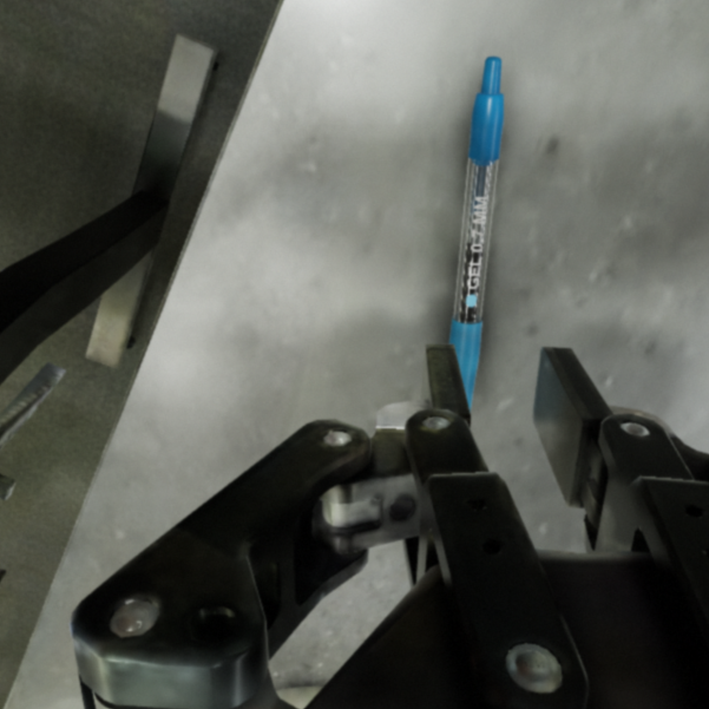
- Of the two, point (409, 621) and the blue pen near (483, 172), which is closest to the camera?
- Point (409, 621) sits closer.
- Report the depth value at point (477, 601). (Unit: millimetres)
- Estimated at 80 millimetres.
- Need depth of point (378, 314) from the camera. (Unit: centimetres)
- 25.5 centimetres, roughly.
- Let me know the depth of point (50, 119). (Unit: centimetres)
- Its depth is about 116.2 centimetres.
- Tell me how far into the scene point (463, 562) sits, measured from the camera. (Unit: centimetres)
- The camera is 8.6 centimetres from point (463, 562).
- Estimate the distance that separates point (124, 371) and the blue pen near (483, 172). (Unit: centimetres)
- Approximately 126.0 centimetres.
